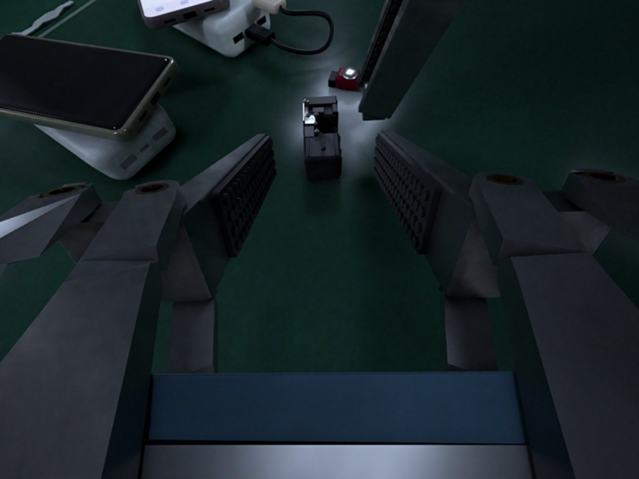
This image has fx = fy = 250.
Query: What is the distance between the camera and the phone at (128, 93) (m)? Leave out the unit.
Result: 0.178
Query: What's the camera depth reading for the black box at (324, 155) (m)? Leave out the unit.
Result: 0.169
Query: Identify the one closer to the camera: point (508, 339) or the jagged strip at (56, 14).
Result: point (508, 339)
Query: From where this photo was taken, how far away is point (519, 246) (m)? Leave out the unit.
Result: 0.030
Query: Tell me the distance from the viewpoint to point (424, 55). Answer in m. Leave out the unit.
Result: 0.121
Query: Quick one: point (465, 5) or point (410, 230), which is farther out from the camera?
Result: point (465, 5)
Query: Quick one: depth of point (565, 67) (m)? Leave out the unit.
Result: 0.229
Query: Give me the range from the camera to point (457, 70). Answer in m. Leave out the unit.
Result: 0.234
